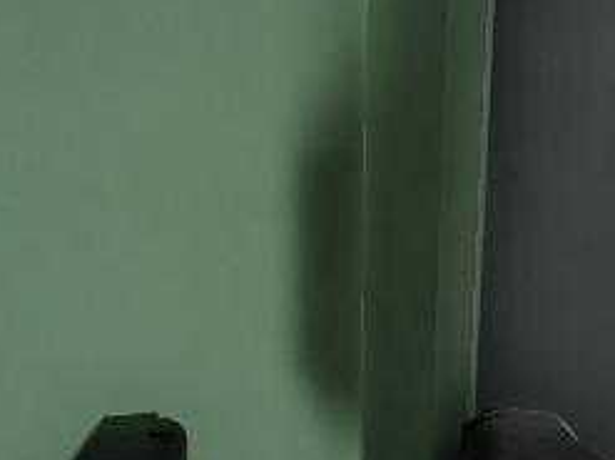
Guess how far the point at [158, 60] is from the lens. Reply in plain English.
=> From the viewpoint of this photo, the point at [158, 60] is 128 mm away.
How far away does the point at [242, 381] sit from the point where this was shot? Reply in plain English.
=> The distance from the camera to the point at [242, 381] comes out to 136 mm.
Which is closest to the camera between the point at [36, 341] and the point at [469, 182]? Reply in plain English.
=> When the point at [36, 341] and the point at [469, 182] are compared by distance to the camera, the closer is the point at [469, 182].
